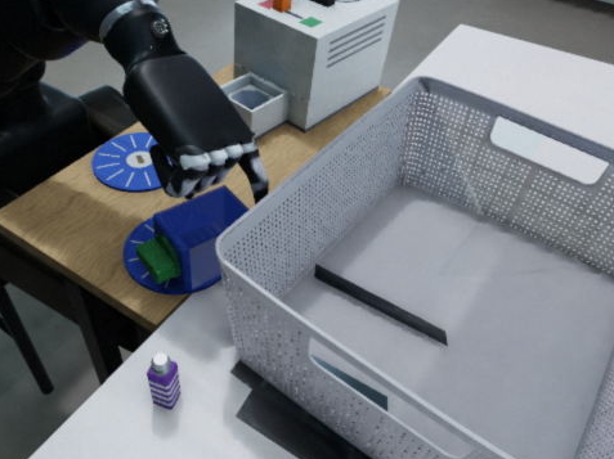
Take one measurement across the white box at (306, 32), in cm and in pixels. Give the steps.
Real size ≈ 21.9 cm
Endpoints: (234, 6), (382, 61)
Size in the image = √((382 - 234)² + (61 - 6)²) = 158 px
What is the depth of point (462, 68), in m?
0.832
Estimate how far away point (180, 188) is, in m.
0.390
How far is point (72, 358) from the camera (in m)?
1.275
